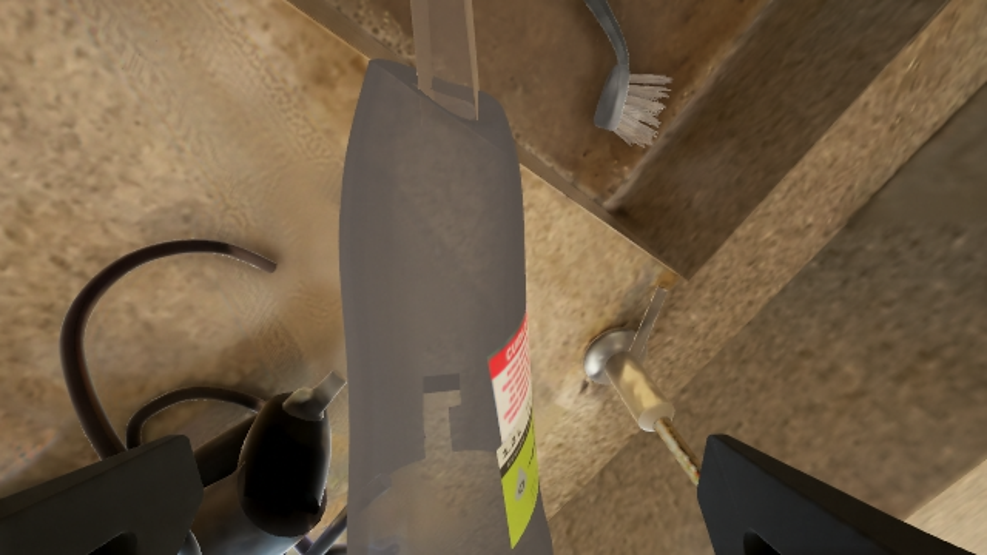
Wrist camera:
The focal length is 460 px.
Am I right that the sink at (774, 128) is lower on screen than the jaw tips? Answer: No.
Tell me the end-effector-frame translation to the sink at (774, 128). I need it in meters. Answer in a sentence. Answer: The fingertips will meet the sink at (774, 128) after a gripper-frame move of 0.199 m to the right, 0.044 m up and 0.264 m forward.
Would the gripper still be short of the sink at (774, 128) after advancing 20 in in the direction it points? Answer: no
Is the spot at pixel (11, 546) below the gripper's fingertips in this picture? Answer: Yes.
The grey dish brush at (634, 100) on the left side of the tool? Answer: no
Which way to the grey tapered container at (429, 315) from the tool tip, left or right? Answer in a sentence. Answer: To line up with the grey tapered container at (429, 315), the gripper must shift left.
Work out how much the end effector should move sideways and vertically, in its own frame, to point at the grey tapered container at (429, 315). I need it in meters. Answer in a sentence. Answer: Aligning the claw with the grey tapered container at (429, 315) in gripper coordinates takes 0.017 m to the left and 0.017 m down.
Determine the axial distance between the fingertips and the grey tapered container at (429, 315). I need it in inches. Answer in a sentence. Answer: The remaining forward travel before the fingers are even with the grey tapered container at (429, 315) is 3.8 in.
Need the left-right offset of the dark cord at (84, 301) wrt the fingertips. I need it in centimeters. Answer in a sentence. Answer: In the left-right direction, the dark cord at (84, 301) is displaced from the claw by 13.6 cm to the left.
